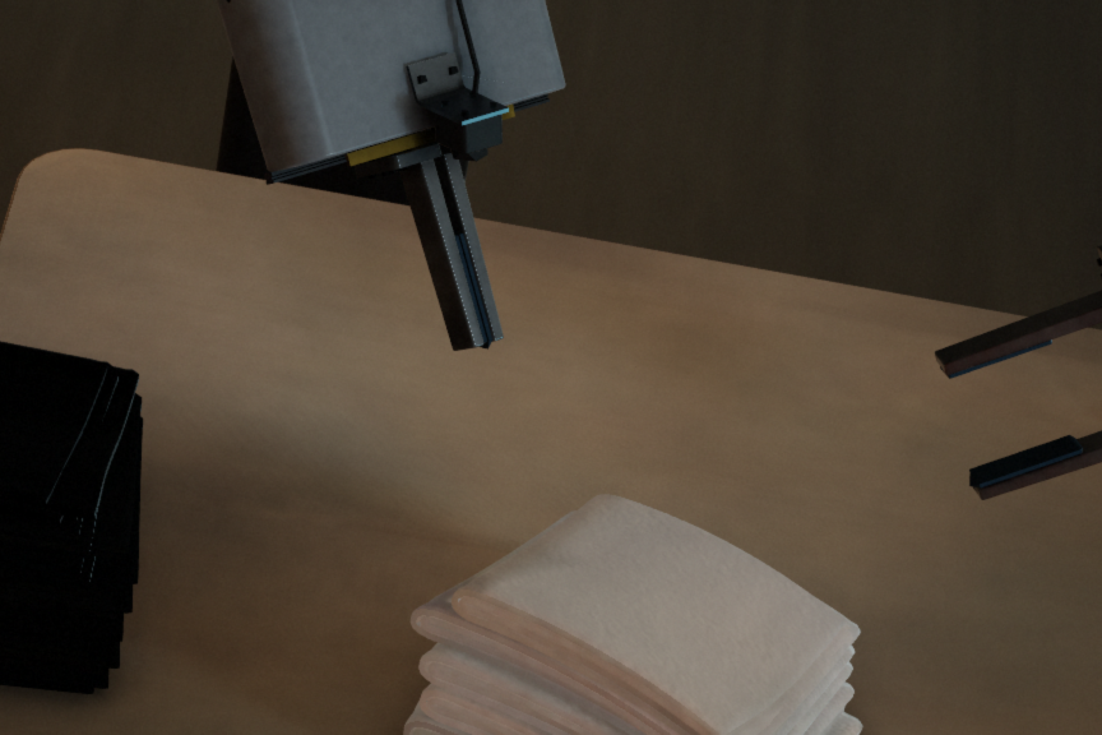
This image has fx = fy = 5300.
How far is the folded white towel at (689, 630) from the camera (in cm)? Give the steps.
Physical span ≈ 14.8 cm
Opposite edges: (529, 544), (808, 694)
Apparent span = √((808 - 529)² + (694 - 544)²) = 317 px
Depth = focal length · physical span / apparent span = 5300 · 14.8 / 317 = 247.4 cm
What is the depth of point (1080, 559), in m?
2.70
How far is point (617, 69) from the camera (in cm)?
436.3
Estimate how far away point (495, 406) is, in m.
2.72
